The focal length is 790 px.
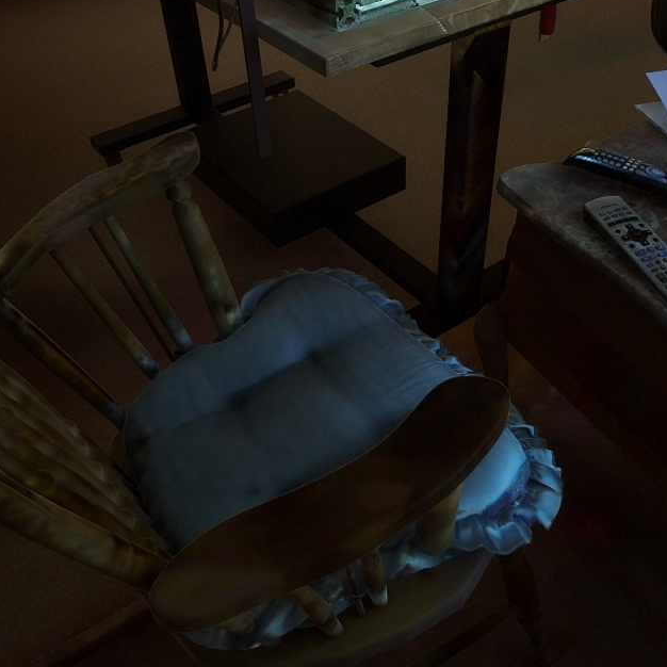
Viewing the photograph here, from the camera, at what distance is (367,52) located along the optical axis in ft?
3.274

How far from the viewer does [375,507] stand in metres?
0.533

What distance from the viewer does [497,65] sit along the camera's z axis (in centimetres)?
117.6

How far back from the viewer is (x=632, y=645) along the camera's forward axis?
115.8 centimetres

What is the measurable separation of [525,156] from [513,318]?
1.124 m

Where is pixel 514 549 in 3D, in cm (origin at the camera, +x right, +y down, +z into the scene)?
(17.4, 20.7, 75.7)

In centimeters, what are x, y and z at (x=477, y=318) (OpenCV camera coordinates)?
(22.4, -2.4, 121.4)

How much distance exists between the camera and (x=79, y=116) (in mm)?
2407

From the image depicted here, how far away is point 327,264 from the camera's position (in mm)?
1836

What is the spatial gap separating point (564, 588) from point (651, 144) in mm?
683

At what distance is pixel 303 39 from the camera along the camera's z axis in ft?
3.303

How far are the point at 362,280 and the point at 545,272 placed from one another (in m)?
0.250

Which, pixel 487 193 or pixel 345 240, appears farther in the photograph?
pixel 345 240

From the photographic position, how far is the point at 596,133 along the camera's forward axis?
7.349 feet

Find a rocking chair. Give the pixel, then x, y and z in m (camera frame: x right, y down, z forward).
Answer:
(445, 432), at (0.081, 0.071, 0.566)

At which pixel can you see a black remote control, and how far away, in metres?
(659, 185), 0.956 metres

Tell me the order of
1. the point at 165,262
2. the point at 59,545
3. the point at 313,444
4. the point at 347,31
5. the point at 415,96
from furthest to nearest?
1. the point at 415,96
2. the point at 165,262
3. the point at 347,31
4. the point at 313,444
5. the point at 59,545

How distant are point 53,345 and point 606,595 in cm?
89.6

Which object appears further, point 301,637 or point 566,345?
point 566,345

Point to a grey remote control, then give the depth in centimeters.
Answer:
(632, 243), 88.7 centimeters
